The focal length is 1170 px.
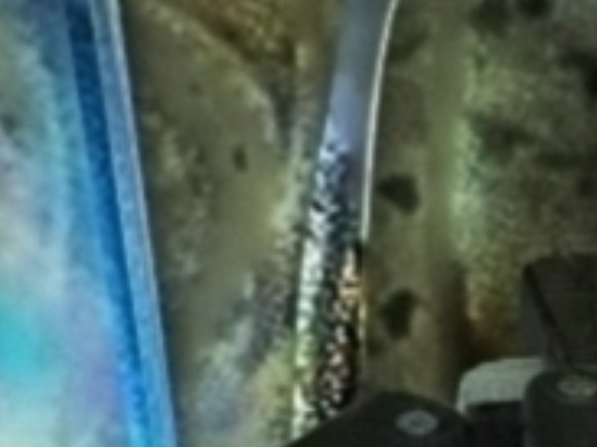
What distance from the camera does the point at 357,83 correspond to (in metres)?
0.172

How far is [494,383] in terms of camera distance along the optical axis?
137 mm

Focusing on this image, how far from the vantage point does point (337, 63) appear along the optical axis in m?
0.172

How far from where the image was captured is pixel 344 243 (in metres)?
0.182

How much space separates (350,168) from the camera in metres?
0.177

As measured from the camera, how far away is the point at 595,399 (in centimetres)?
11.9

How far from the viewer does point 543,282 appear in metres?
0.156
